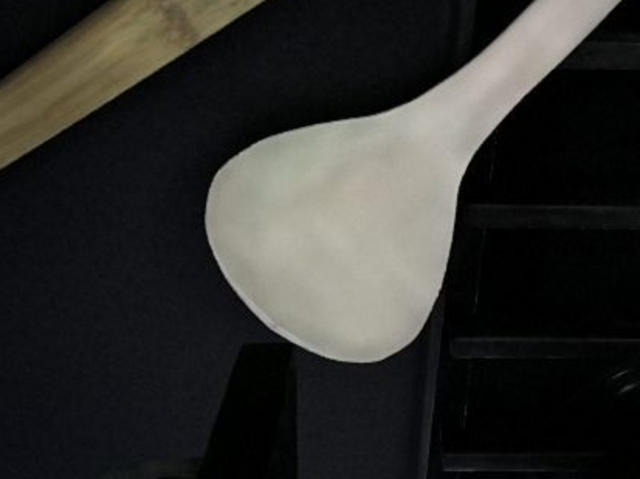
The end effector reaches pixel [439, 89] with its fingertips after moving one centimetre left, zero centimetres up and twenty centimetres forward.
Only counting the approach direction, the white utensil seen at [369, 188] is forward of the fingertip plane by twenty-one centimetres.
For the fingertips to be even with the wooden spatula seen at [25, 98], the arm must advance nineteen centimetres.
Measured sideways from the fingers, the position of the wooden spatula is fourteen centimetres left.
